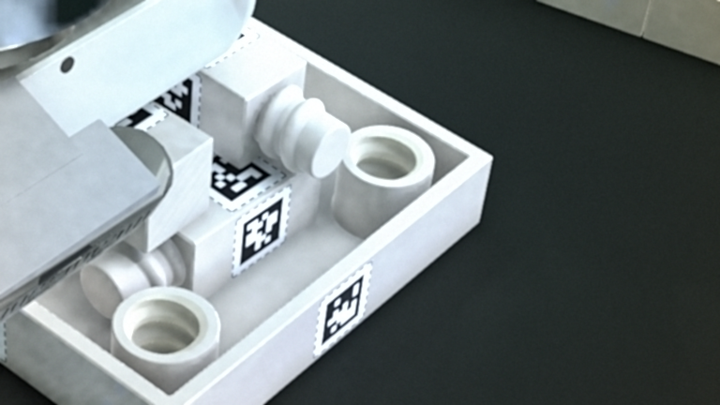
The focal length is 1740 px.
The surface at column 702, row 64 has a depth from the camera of seventy-one centimetres.
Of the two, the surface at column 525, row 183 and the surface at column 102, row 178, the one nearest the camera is the surface at column 102, row 178.
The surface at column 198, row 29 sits fifty-two centimetres from the camera.
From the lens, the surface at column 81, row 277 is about fifty-five centimetres away.
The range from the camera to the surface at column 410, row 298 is fifty-nine centimetres.
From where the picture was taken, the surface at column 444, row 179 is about fifty-nine centimetres away.
